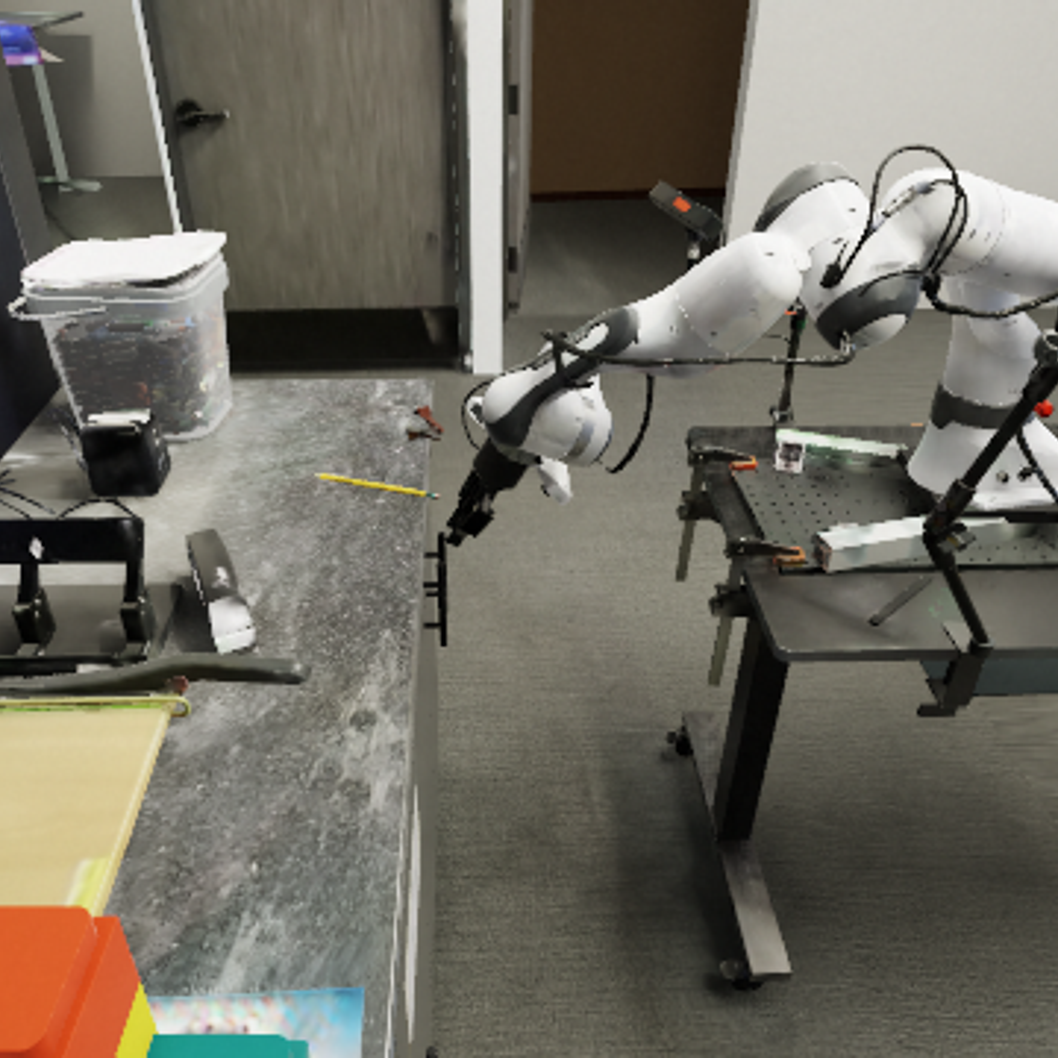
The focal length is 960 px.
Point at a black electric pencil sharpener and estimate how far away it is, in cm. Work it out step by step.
Location: (124, 459)
Opposite edges: (124, 409), (124, 496)
Apparent span = 496 - 409 = 87 px
Real span ≈ 11.7 cm
Distance = focal length × real span / apparent span = 960 × 11.7 / 87 = 129.1 cm
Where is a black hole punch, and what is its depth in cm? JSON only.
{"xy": [139, 633], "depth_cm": 101.2}
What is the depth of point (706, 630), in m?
2.438
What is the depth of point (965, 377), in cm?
128.6
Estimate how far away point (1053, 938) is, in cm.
171.5
